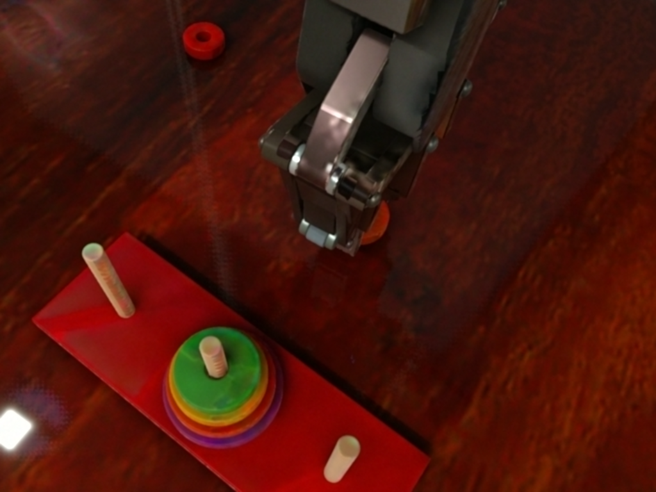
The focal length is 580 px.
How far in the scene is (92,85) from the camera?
1.144ft

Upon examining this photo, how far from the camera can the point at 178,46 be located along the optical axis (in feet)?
1.212

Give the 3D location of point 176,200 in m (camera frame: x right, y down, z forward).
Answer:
(-0.082, -0.024, 0.316)

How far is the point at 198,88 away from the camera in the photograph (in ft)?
1.164

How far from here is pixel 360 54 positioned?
17.4 centimetres

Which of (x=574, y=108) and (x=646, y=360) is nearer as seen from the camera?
(x=646, y=360)

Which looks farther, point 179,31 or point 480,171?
point 179,31

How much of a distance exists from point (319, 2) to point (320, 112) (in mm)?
31

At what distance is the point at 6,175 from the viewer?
0.314 metres

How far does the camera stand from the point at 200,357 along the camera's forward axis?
0.233m

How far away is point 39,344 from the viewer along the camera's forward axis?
10.75 inches

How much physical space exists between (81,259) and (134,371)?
71 mm

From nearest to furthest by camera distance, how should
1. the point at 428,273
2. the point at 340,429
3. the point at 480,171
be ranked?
the point at 340,429
the point at 428,273
the point at 480,171

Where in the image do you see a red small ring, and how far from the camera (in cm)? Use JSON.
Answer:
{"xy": [192, 39], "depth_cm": 36.1}

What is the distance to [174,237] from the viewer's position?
30.6 centimetres

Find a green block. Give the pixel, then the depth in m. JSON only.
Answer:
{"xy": [238, 361], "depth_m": 0.234}

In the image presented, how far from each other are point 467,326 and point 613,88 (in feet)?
0.678

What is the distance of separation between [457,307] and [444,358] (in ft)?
0.095

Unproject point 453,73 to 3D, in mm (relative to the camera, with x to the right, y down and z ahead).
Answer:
(38, -53, 179)
